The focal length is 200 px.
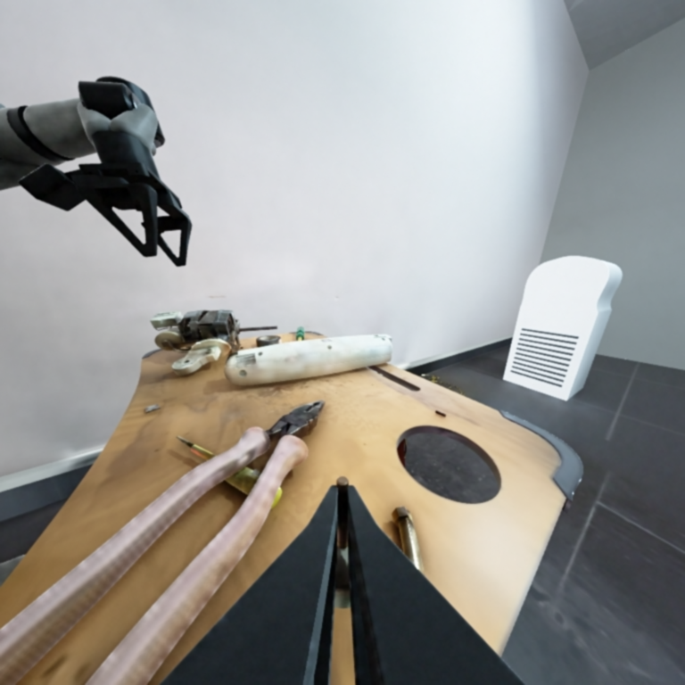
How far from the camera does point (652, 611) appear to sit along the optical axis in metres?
0.43

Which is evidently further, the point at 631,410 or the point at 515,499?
the point at 631,410

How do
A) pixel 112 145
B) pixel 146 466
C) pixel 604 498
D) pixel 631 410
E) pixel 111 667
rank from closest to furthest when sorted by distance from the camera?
pixel 111 667, pixel 146 466, pixel 112 145, pixel 604 498, pixel 631 410

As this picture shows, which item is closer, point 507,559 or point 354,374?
point 507,559

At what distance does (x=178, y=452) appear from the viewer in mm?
178

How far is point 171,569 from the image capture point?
105 mm

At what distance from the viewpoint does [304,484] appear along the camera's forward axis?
15.1 cm

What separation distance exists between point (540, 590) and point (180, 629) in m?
0.78

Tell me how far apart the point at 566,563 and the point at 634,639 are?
0.370 ft

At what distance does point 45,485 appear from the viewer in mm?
606

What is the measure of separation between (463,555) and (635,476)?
1.24 meters

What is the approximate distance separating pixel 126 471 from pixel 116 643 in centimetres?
11.1

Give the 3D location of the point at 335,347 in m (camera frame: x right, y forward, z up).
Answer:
(-0.011, 0.330, -0.008)

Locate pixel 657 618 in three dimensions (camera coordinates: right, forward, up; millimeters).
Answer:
(654, 421, -573)

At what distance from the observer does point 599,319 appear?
1155 mm

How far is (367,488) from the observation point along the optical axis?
14.9 centimetres

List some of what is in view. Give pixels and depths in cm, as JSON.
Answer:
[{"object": "white plastic housing", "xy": [286, 358], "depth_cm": 29.7}, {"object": "pink handled pliers", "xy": [56, 621], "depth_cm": 6.8}, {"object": "grey motor", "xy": [210, 334], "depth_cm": 39.7}]

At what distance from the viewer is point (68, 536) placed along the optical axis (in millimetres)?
119
